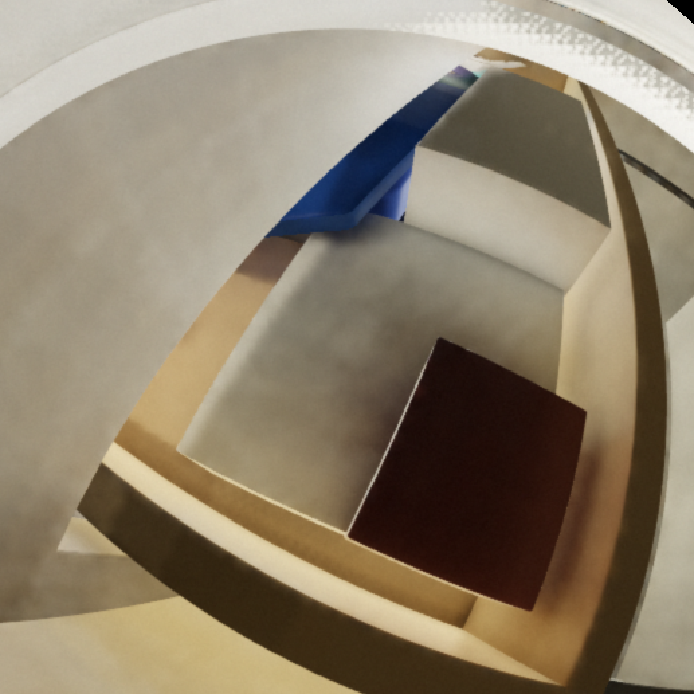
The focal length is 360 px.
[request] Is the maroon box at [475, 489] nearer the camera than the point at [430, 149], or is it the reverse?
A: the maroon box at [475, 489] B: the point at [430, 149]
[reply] A
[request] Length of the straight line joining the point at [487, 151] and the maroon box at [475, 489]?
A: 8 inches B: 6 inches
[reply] B
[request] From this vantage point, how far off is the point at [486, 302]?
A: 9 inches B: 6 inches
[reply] B
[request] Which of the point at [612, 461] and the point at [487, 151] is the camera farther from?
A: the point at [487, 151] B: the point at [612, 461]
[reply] A
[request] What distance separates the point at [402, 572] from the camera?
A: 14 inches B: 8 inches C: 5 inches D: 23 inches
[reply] C
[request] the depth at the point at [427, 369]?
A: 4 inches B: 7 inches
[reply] A
